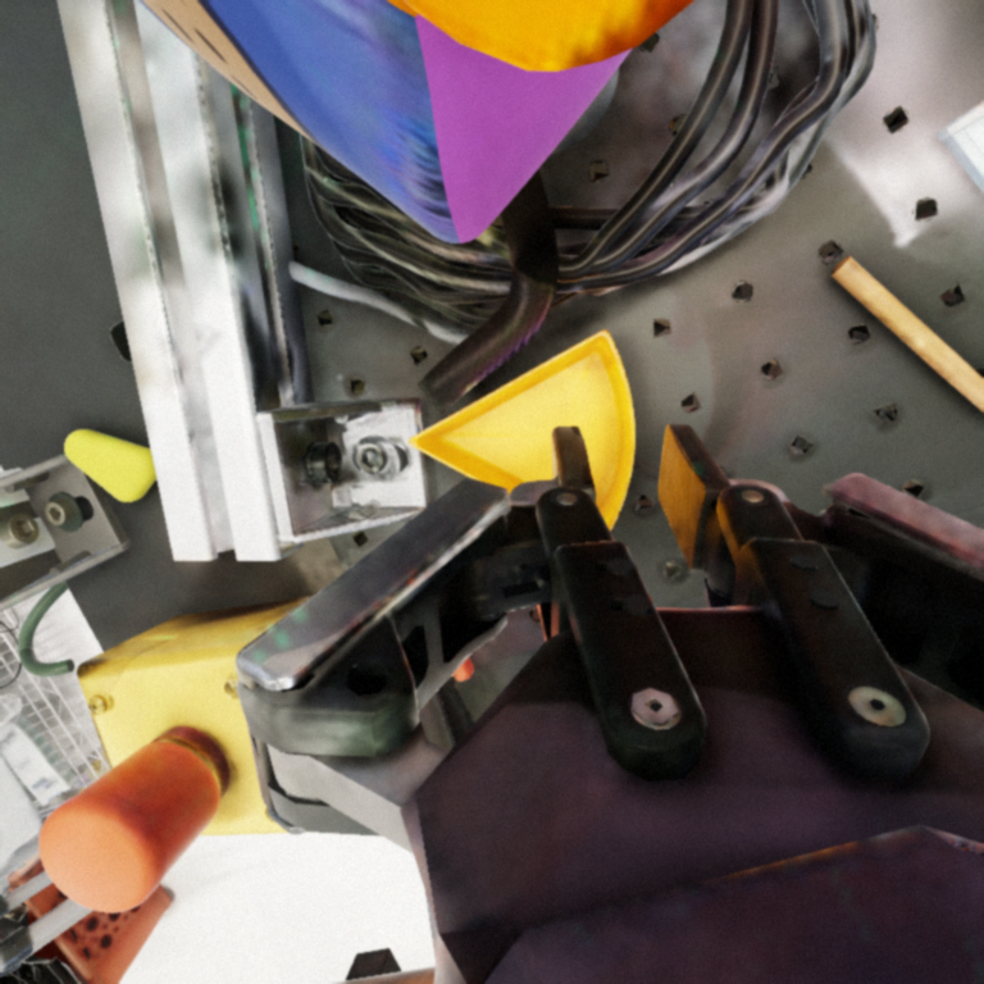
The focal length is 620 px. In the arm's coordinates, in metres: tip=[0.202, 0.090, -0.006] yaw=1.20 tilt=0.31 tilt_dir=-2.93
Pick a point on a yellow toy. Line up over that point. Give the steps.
Yellow toy: at (117, 460)
Going straight down, the gripper lands at: (620, 440)
Gap right in the image: about -0.197 m
Gap up in the image: about -0.014 m
Image right, in the arm's axes = (cos(yaw), sin(yaw)) = (cos(1.20), sin(1.20)) = (0.362, 0.932)
Image up, in the arm's axes = (-sin(yaw), cos(yaw)) = (-0.932, 0.362)
Move = gap right * image right + gap up * image up = -0.197 * (0.362, 0.932) + (-0.014) * (-0.932, 0.362) = (-0.058, -0.189) m
Target = tip + move = (0.202, 0.090) + (-0.058, -0.189) = (0.144, -0.099) m
Distance to move = sqrt((-0.058)^2 + (-0.189)^2) = 0.198 m
Lined up before moving (within 0.02 m)? 0.198 >= 0.02, so no
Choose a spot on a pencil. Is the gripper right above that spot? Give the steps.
Pencil: at (888, 313)
Going straight down, the gripper lands at: (620, 440)
Gap right in the image: about 0.072 m
Gap up in the image: about 0.038 m
Image right, in the arm's axes = (cos(yaw), sin(yaw)) = (cos(1.20), sin(1.20)) = (0.362, 0.932)
Image up, in the arm's axes = (-sin(yaw), cos(yaw)) = (-0.932, 0.362)
Move = gap right * image right + gap up * image up = 0.072 * (0.362, 0.932) + 0.038 * (-0.932, 0.362) = (-0.009, 0.081) m
Target = tip + move = (0.202, 0.090) + (-0.009, 0.081) = (0.193, 0.171) m
Distance to move = sqrt((-0.009)^2 + 0.081^2) = 0.081 m
Lined up (within 0.02 m)? 0.081 >= 0.02, so no
